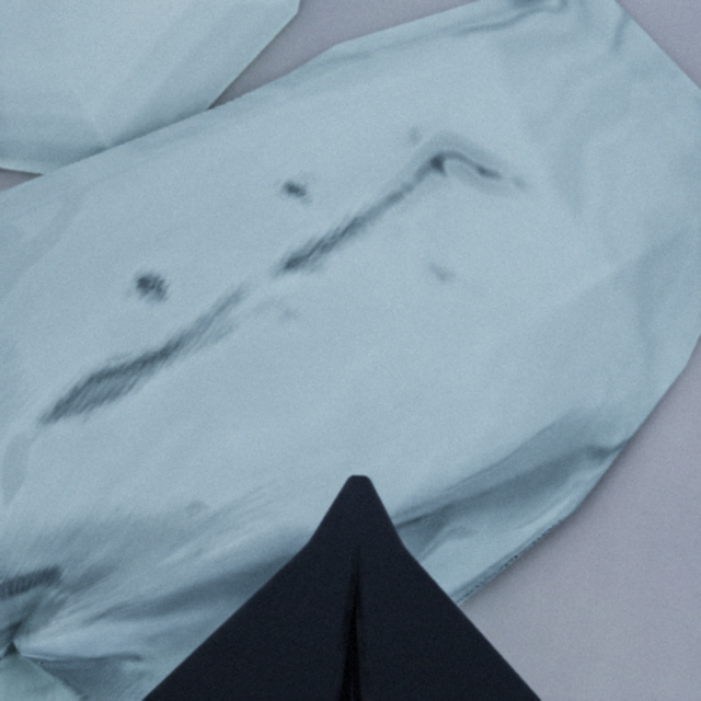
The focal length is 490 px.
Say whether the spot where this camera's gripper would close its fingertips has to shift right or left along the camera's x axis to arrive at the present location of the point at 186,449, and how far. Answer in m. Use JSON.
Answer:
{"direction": "left", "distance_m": 0.067}

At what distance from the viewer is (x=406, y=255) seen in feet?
0.772

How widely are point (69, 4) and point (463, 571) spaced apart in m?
0.393

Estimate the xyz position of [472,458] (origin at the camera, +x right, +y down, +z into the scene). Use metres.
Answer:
(0.053, 0.047, 0.212)

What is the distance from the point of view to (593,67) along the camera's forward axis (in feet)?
0.993

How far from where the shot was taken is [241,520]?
184 mm

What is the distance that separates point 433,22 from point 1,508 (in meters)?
0.371

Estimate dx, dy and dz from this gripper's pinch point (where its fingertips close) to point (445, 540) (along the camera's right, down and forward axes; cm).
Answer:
(4.0, 5.1, 10.6)

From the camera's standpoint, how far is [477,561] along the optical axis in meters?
0.228

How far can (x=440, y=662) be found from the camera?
51mm

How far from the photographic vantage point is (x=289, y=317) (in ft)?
0.724

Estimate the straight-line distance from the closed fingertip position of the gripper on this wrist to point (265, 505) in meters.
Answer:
0.087

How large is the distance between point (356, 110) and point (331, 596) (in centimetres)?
27.0

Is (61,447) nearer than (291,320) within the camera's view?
Yes

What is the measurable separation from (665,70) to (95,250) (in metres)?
0.363

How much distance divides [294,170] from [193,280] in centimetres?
8.3

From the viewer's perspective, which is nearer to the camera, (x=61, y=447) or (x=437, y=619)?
(x=437, y=619)

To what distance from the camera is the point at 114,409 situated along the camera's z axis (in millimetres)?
195

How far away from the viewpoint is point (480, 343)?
0.732ft

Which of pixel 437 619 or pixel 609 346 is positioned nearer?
pixel 437 619

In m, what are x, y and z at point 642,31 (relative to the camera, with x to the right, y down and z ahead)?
(0.197, -0.215, 0.332)

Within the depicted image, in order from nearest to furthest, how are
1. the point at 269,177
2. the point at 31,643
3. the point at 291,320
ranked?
the point at 31,643, the point at 291,320, the point at 269,177

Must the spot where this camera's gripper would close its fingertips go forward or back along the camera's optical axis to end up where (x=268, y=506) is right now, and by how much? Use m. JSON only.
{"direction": "forward", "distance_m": 0.076}

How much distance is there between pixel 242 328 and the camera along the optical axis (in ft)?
0.707

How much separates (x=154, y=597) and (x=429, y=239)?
0.188 m

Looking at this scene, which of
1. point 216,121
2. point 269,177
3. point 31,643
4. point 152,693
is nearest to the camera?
point 152,693

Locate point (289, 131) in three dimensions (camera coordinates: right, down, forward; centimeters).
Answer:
(-3.3, -11.8, 26.7)
